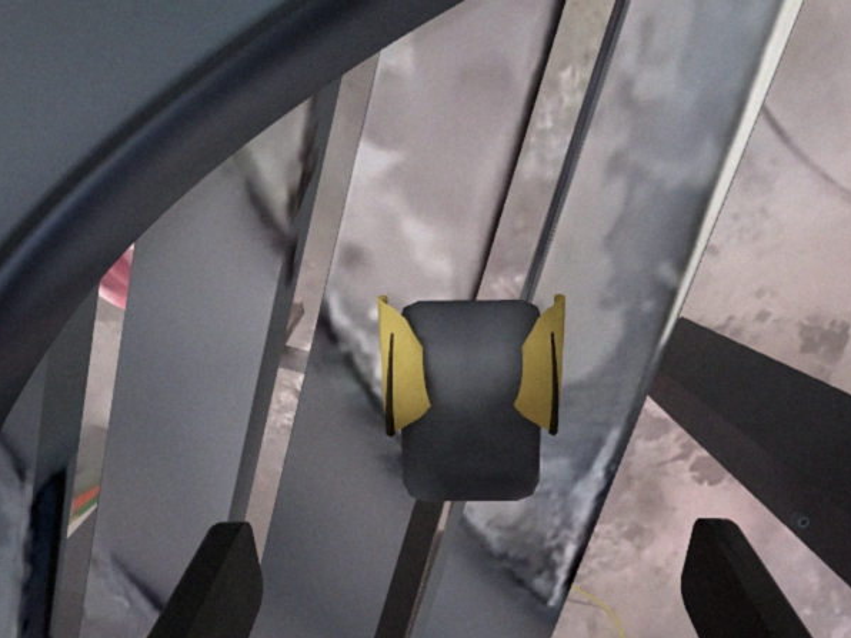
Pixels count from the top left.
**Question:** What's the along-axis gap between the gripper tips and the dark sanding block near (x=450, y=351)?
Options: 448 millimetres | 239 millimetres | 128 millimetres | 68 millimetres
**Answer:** 68 millimetres

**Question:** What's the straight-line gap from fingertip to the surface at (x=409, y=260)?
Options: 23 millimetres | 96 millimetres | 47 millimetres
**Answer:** 96 millimetres

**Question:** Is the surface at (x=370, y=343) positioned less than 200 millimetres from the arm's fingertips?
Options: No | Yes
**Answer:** Yes

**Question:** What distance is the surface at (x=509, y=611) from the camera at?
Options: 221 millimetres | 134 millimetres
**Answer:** 221 millimetres

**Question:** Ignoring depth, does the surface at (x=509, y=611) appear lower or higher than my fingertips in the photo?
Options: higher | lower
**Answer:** lower

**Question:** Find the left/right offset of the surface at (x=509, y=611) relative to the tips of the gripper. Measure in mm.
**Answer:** Right 19 millimetres

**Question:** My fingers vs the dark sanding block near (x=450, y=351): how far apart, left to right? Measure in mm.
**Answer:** Left 5 millimetres

